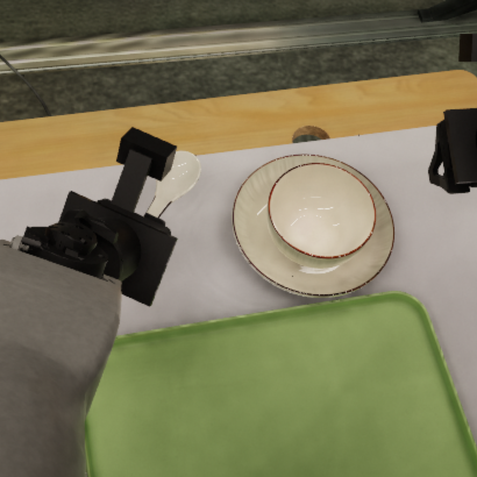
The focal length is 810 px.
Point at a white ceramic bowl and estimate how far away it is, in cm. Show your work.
Pixel: (329, 228)
Opposite edges: (266, 215), (375, 215)
Size in the image = 375 - 266 = 109 px
Physical size ≈ 11.8 cm
Distance = focal length * physical size / size in the image = 810 * 11.8 / 109 = 87.7 cm
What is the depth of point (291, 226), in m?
0.893
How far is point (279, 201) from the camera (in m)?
0.885
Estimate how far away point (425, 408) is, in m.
0.827
